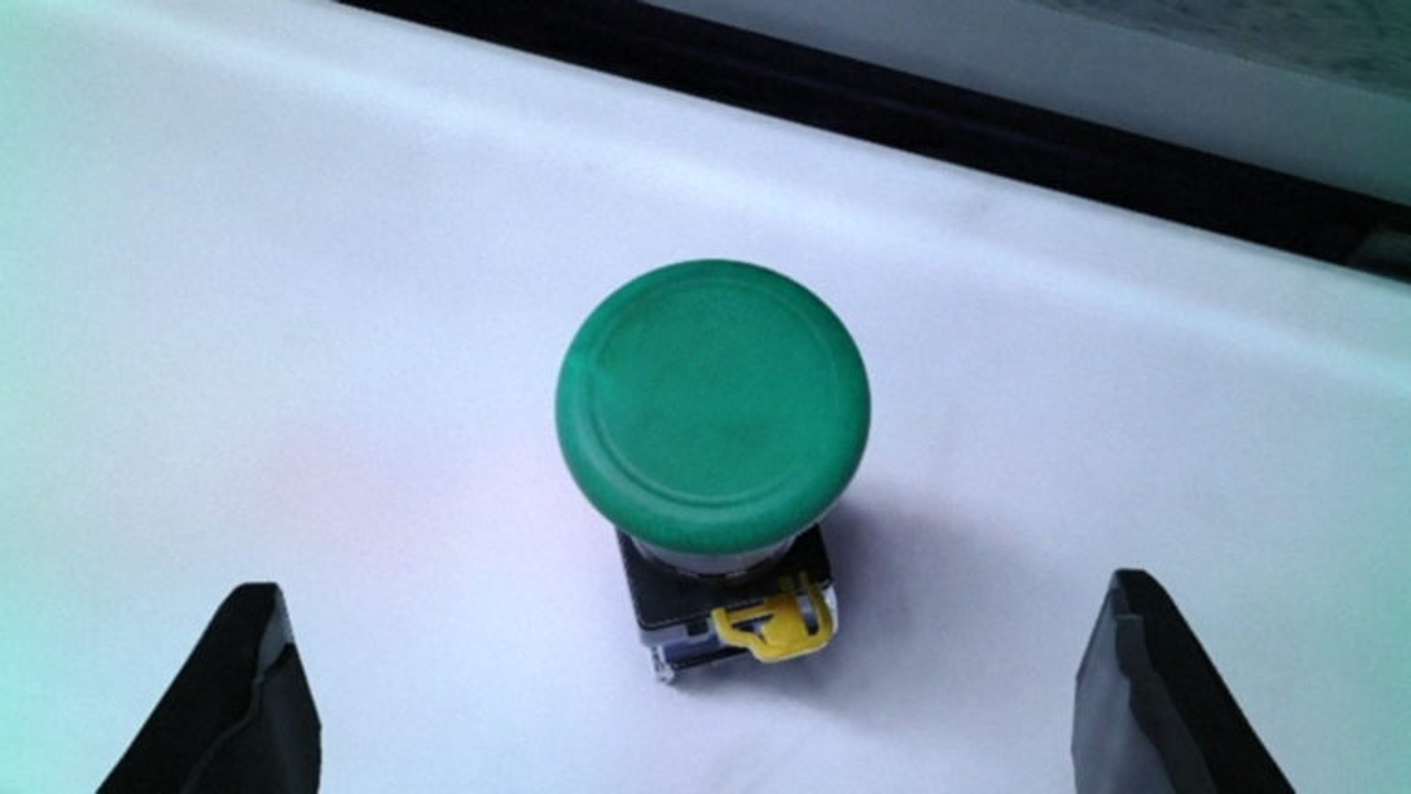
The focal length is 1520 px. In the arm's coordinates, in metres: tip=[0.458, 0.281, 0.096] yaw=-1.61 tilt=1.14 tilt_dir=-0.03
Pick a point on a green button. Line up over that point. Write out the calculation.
Green button: at (677, 375)
Spot straight below the gripper: below the image
Gap right in the image: about -0.003 m
Gap up in the image: about 0.040 m
Image right, in the arm's axes = (cos(yaw), sin(yaw)) = (cos(-1.61), sin(-1.61)) = (-0.039, -0.999)
Image up, in the arm's axes = (-sin(yaw), cos(yaw)) = (0.999, -0.039)
Move = gap right * image right + gap up * image up = -0.003 * (-0.039, -0.999) + 0.040 * (0.999, -0.039) = (0.040, 0.001) m
Target = tip + move = (0.458, 0.281) + (0.040, 0.001) = (0.498, 0.282) m
Distance to move = sqrt(0.040^2 + 0.001^2) = 0.040 m
Lined up to begin with (within 0.02 m)? 0.040 >= 0.02, so no
